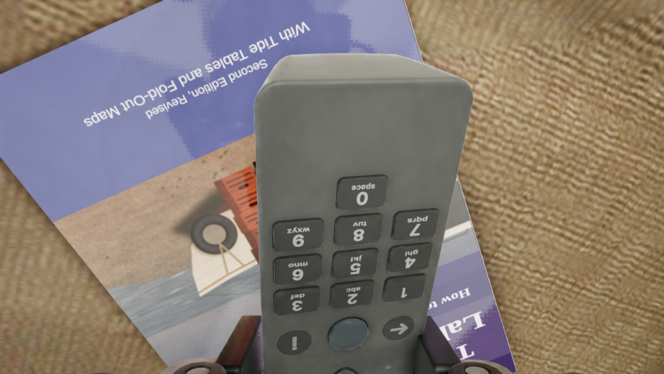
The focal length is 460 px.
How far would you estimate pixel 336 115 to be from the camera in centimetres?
8.6

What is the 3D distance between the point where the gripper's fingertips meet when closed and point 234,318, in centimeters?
7.6

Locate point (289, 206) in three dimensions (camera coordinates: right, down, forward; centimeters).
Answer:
(-0.9, 0.4, 9.4)

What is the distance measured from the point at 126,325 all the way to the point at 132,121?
0.10 meters

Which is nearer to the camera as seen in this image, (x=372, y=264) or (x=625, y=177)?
(x=372, y=264)

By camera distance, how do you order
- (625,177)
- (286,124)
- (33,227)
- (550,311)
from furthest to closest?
1. (550,311)
2. (625,177)
3. (33,227)
4. (286,124)

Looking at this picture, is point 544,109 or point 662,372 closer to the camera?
point 544,109

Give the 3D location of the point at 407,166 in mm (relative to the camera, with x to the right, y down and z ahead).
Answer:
(16, -4, 96)

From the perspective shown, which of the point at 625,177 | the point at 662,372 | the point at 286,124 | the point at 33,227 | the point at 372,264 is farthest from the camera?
the point at 662,372

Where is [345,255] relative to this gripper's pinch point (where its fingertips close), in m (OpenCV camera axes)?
(0.002, -0.035, -0.041)

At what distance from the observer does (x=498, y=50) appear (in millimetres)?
186

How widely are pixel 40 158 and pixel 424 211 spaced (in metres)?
0.14

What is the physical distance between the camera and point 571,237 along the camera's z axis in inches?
8.65

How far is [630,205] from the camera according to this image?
21.8cm

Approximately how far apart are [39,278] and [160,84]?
0.329 ft

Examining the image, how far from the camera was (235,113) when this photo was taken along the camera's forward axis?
16.8 centimetres

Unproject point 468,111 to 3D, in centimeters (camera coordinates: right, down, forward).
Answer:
(2.7, -1.5, 9.2)

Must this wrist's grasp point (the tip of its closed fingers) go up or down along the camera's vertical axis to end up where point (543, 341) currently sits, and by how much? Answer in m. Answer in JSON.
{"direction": "down", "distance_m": 0.035}

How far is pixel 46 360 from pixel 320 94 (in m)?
0.20

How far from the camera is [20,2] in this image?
15.0 centimetres

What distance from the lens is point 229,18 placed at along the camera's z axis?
0.15m

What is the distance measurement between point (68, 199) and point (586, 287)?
0.809 feet

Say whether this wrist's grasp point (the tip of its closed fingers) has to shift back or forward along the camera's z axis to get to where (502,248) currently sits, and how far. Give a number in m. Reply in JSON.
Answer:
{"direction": "forward", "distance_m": 0.072}

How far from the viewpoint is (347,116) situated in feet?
0.28

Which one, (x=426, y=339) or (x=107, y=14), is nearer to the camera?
(x=426, y=339)

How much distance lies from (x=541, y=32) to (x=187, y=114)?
14.4 centimetres

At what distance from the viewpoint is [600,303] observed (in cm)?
24.5
